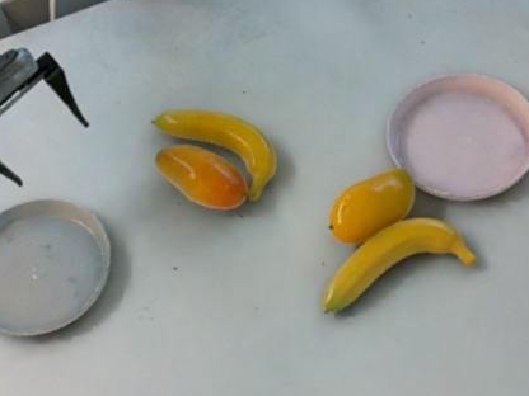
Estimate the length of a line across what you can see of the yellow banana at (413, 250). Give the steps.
Actual size ≈ 15.4 cm
Edges: (332, 278), (460, 235)
Size in pixels = √((460 − 332)² + (278 − 235)²) = 135 px
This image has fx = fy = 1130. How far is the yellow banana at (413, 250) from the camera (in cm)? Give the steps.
Depth = focal length × actual size ÷ size in pixels = 1130 × 15.4 ÷ 135 = 128.9 cm
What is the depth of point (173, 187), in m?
1.396
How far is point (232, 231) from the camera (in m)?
1.350
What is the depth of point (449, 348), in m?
1.233
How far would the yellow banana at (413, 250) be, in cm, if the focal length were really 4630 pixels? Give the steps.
Depth = focal length × actual size ÷ size in pixels = 4630 × 15.4 ÷ 135 = 528.2 cm
